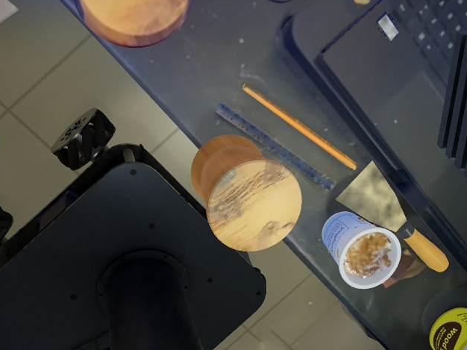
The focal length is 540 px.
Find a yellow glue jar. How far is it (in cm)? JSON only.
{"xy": [458, 322], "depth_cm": 73.2}
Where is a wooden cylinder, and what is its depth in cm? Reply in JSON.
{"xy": [234, 201], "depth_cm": 49.7}
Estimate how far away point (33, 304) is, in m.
1.100
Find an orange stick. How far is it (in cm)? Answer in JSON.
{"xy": [353, 167], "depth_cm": 63.7}
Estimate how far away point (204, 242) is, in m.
1.155
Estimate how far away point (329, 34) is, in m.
0.574
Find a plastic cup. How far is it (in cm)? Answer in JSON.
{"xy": [359, 240], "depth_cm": 60.4}
